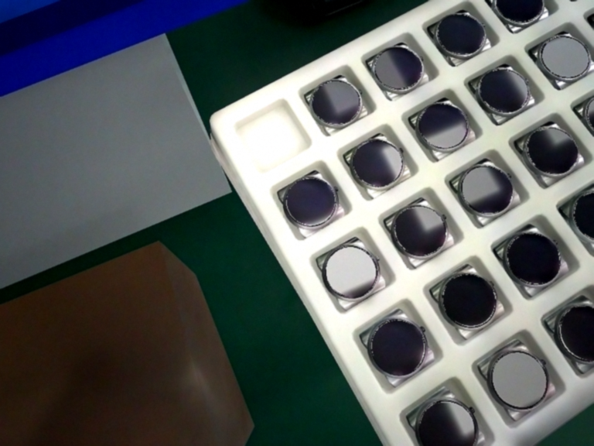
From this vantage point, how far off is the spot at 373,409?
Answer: 41.4 cm
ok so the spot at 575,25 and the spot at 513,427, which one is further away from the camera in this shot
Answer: the spot at 575,25
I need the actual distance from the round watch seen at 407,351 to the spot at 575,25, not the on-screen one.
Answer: 34.7 cm
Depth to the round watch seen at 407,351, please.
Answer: 42.6 cm
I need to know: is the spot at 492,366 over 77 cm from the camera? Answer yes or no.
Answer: no
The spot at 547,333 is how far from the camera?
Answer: 43.8 cm
